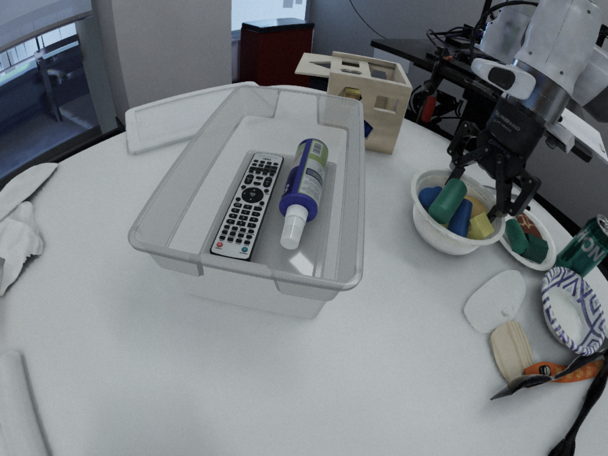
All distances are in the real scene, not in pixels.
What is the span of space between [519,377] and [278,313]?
285mm

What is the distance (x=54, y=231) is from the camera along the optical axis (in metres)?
0.356

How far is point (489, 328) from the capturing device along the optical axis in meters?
0.322

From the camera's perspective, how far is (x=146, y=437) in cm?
21.4

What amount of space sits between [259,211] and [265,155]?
122 mm

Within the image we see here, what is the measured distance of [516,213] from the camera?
0.322 m

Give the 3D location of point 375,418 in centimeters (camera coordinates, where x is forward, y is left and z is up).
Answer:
(25.2, -7.0, -18.8)

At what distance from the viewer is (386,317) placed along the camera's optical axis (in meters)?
0.329

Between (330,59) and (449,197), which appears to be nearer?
(449,197)

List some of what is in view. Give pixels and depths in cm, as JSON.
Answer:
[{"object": "toy bread slice", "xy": [509, 337], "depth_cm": 30.7}, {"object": "remote control", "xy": [249, 224], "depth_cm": 36.7}, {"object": "wooden shape sorter", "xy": [383, 105], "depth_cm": 60.4}, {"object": "patterned paper bowl", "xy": [583, 325], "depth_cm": 31.5}]

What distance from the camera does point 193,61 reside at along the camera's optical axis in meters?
1.509

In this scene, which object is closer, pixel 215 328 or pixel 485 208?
pixel 215 328

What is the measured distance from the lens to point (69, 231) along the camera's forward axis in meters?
0.360

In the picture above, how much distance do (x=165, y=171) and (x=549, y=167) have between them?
2.190 m

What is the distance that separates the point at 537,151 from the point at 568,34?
1.902 meters

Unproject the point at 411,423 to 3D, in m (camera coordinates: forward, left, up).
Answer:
(0.248, -0.108, -0.197)

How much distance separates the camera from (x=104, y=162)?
469mm
